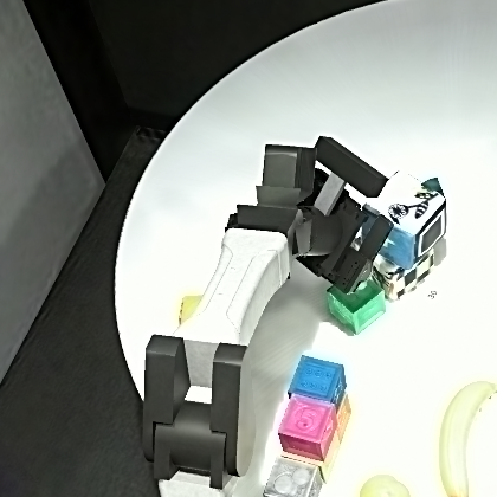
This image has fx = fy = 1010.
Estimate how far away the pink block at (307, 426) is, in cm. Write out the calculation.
True size ≈ 7.5 cm
Edges: (300, 455), (315, 398)
Size in pixels = √((315 − 300)² + (455 − 398)²) = 59 px
Depth = focal length × true size ÷ size in pixels = 1010 × 7.5 ÷ 59 = 128.4 cm
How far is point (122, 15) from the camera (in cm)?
228.9
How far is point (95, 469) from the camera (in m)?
2.17
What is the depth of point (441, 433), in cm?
124.4
